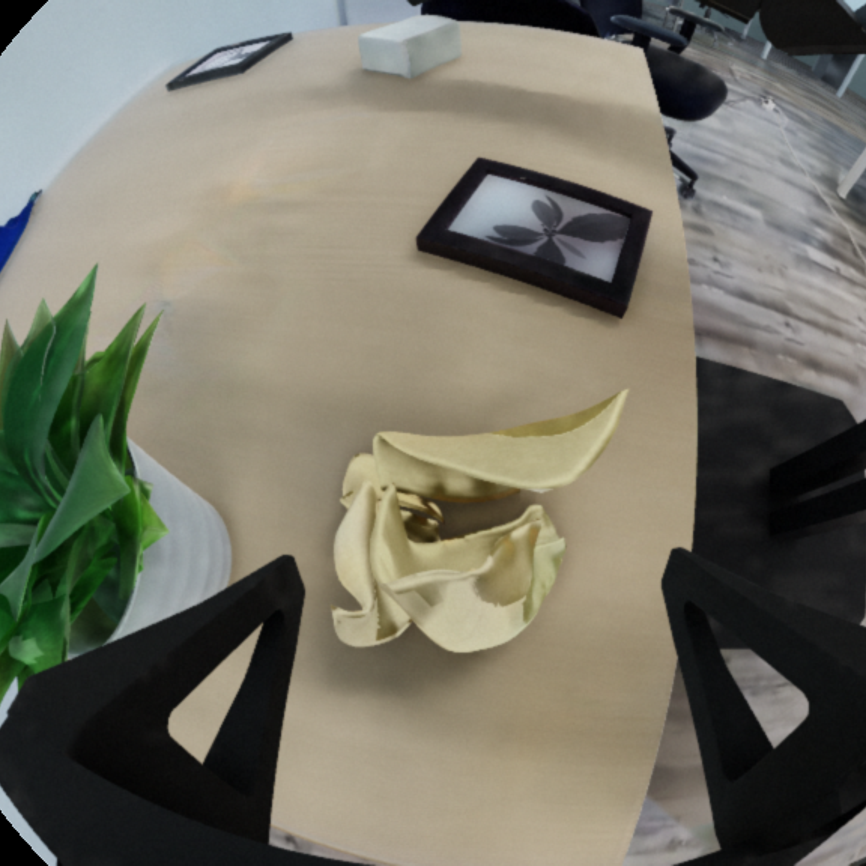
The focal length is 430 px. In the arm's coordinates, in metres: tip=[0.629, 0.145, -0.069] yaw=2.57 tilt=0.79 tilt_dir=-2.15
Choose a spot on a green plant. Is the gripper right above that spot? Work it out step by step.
Green plant: pixel (105, 532)
Where the gripper would land: (482, 578)
Gap right in the picture ≈ -0.165 m
Gap up in the picture ≈ 0.007 m
Picture right, in the arm's axes = (cos(yaw), sin(yaw)) = (cos(2.57), sin(2.57)) = (-0.841, 0.541)
Picture up, in the arm's axes = (-sin(yaw), cos(yaw)) = (-0.541, -0.841)
Move = gap right × picture right + gap up × picture up = -0.165 × (-0.841, 0.541) + 0.007 × (-0.541, -0.841) = (0.135, -0.095) m
Goal = tip + move = (0.629, 0.145) + (0.135, -0.095) = (0.764, 0.050) m
Distance to move = √(0.135² + (-0.095)²) = 0.165 m
Lined up (within 0.02 m)? 0.165 ≥ 0.02, so no
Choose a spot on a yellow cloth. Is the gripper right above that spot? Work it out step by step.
Yellow cloth: pixel (394, 573)
Where the gripper would land: (482, 578)
Gap right in the picture ≈ -0.036 m
Gap up in the picture ≈ 0.003 m
Picture right, in the arm's axes = (cos(yaw), sin(yaw)) = (cos(2.57), sin(2.57)) = (-0.841, 0.541)
Picture up, in the arm's axes = (-sin(yaw), cos(yaw)) = (-0.541, -0.841)
Move = gap right × picture right + gap up × picture up = -0.036 × (-0.841, 0.541) + 0.003 × (-0.541, -0.841) = (0.029, -0.022) m
Goal = tip + move = (0.629, 0.145) + (0.029, -0.022) = (0.658, 0.123) m
Distance to move = √(0.029² + (-0.022)²) = 0.036 m
Lined up (within 0.02 m)? 0.036 ≥ 0.02, so no
